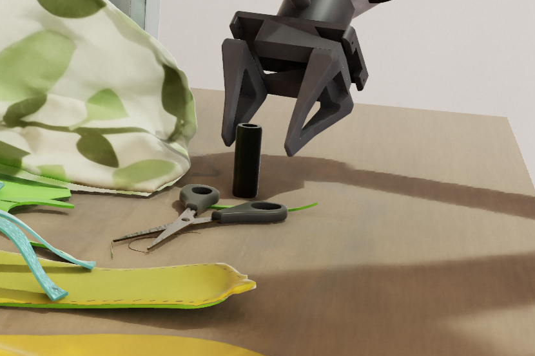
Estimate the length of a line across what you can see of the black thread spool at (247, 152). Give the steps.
Actual span ≈ 5.7 cm
Edges: (244, 198), (249, 123)
Span in the image = √((249 − 244)² + (198 − 123)²) = 75 px
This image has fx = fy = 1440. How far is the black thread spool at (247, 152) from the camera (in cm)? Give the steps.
Depth = focal length × actual span ÷ span in the image = 1440 × 5.7 ÷ 75 = 109.4 cm
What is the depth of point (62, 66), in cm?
111.7
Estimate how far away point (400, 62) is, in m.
2.804
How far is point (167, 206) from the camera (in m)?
1.047
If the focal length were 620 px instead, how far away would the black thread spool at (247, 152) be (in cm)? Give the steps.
Depth = focal length × actual span ÷ span in the image = 620 × 5.7 ÷ 75 = 47.1 cm
